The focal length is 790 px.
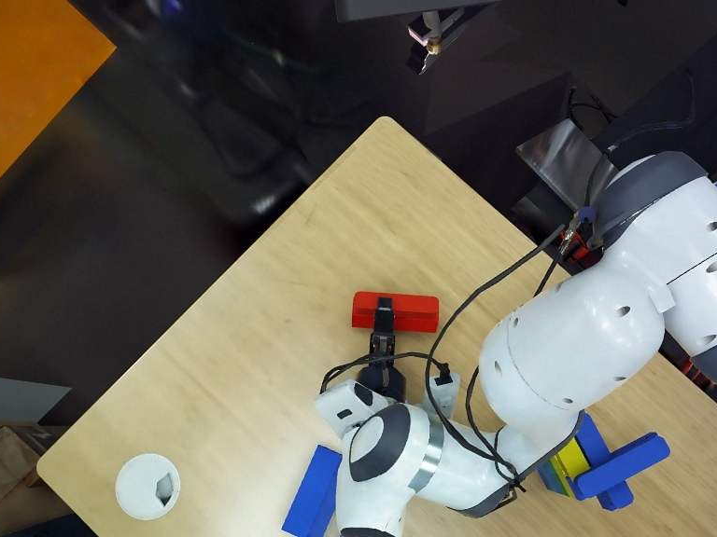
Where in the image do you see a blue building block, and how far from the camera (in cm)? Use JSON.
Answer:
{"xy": [653, 445], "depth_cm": 95.9}

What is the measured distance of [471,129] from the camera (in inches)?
82.26

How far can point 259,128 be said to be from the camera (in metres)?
2.098

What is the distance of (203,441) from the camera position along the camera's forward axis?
1174 mm

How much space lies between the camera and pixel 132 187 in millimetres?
2070

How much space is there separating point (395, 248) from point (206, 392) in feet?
1.177

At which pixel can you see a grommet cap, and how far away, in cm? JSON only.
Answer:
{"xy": [144, 502], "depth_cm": 115.6}

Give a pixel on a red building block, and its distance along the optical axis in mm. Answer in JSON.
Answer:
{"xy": [412, 310], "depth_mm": 1133}

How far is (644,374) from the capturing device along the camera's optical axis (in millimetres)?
1183

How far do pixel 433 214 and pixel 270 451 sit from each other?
438 mm

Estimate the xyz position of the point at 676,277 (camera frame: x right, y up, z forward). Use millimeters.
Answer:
(266, -7, 650)

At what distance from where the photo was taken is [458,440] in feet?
2.619

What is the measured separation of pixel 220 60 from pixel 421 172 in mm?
1082

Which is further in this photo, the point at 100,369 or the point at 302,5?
the point at 302,5

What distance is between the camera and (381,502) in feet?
2.914

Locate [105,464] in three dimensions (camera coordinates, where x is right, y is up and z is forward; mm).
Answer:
(-369, -287, 1170)

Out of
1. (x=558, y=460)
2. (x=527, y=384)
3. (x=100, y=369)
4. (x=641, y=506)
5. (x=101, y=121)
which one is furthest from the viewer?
(x=101, y=121)

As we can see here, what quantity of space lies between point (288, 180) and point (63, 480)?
3.542 ft

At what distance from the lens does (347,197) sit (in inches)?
49.04

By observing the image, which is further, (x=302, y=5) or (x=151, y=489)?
(x=302, y=5)
